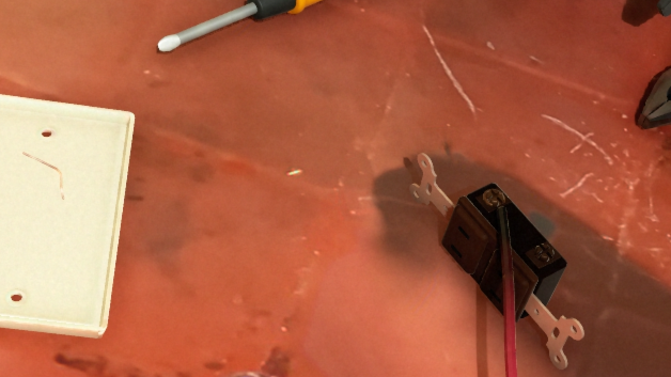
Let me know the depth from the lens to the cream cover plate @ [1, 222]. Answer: Somewhere near 58.0 cm.
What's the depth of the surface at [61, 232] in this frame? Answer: Estimated at 58.3 cm.
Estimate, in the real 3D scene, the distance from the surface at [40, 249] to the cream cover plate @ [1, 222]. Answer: My estimate is 2.0 cm.
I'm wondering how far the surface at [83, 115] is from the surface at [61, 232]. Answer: 6.2 cm or so.
